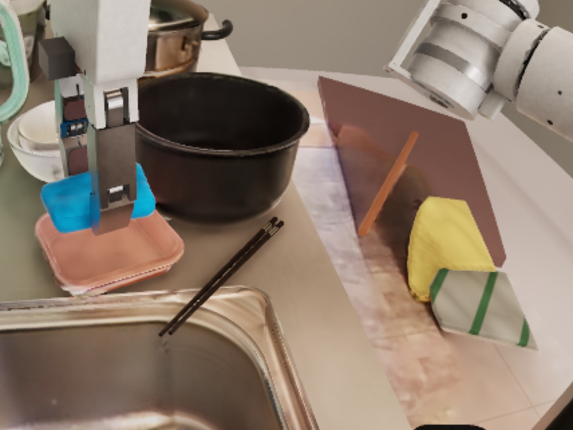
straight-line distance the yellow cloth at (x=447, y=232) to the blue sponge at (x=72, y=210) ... 148 centimetres.
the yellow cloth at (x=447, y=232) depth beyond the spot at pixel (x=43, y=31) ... 88 centimetres.
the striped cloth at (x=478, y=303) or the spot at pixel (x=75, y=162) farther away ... The striped cloth at (x=478, y=303).
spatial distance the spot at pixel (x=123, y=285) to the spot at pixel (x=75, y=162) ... 14 centimetres.
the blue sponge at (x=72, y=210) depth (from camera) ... 48 centimetres.
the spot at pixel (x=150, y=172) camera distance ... 60 centimetres.
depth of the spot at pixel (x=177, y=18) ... 85 centimetres.
